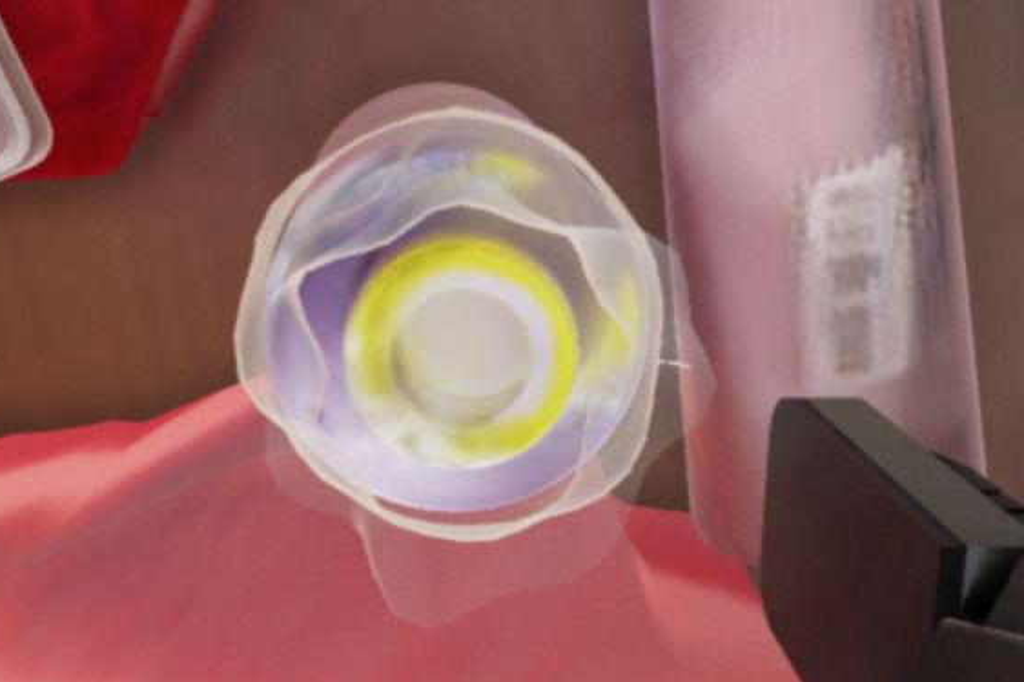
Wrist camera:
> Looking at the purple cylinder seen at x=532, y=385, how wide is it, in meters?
0.053 meters
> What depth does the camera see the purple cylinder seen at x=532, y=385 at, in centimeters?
13.2 centimeters
